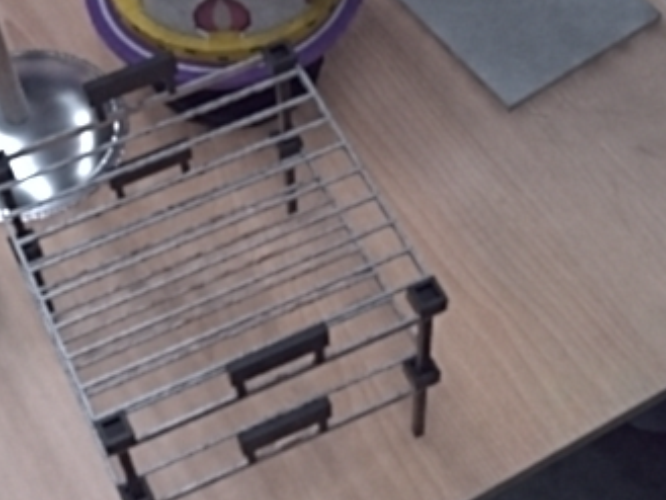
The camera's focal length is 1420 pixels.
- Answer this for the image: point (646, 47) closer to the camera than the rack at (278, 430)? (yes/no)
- No
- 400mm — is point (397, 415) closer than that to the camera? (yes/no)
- No
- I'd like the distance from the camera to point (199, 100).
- Roughly 973mm
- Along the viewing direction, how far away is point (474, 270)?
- Roughly 903mm
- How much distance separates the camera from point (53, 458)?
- Roughly 838mm
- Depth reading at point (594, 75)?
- Roughly 987mm
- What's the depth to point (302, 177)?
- Roughly 947mm
